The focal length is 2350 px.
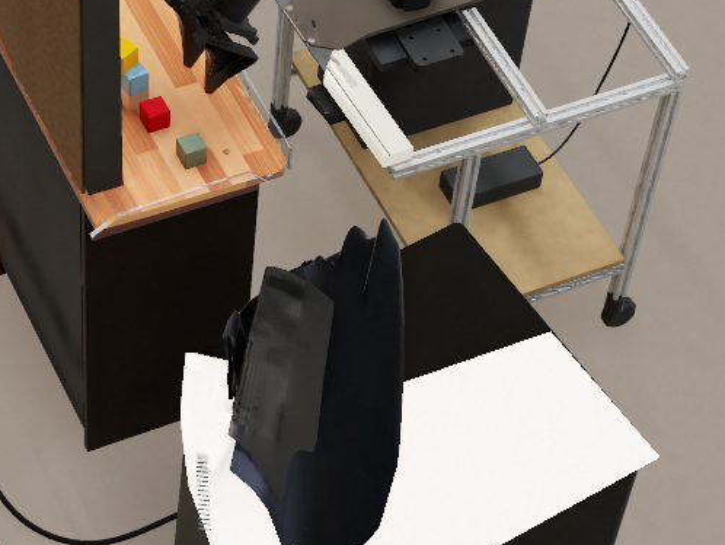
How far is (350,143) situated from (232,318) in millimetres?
691

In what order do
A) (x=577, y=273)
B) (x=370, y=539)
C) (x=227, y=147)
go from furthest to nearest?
(x=577, y=273) → (x=227, y=147) → (x=370, y=539)

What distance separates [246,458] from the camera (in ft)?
8.73

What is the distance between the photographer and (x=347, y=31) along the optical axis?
301.6cm

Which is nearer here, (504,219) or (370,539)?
(370,539)

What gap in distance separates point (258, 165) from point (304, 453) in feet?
1.37

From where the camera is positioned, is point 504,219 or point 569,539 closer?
point 569,539

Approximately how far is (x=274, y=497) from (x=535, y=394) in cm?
35.0

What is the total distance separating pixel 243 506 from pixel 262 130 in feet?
1.74

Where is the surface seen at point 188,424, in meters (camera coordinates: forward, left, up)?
(2.698, 0.200, -0.175)

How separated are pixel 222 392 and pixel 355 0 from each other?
23.88 inches

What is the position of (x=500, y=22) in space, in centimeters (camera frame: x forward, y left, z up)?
(333.6, -19.4, 35.3)

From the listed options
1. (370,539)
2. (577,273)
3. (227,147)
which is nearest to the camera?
(370,539)

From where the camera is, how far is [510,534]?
264.1 centimetres

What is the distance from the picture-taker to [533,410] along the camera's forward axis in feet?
9.03

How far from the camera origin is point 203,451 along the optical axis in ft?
8.78

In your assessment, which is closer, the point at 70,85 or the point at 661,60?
the point at 70,85

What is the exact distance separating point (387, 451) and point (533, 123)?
52.8 centimetres

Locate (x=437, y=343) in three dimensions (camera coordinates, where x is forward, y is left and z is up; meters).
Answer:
(2.808, -0.090, -0.084)

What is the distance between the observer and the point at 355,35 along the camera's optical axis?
3.01m

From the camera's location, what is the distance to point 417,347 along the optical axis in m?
2.80

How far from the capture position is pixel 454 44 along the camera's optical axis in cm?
305.3

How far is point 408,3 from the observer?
9.962 ft
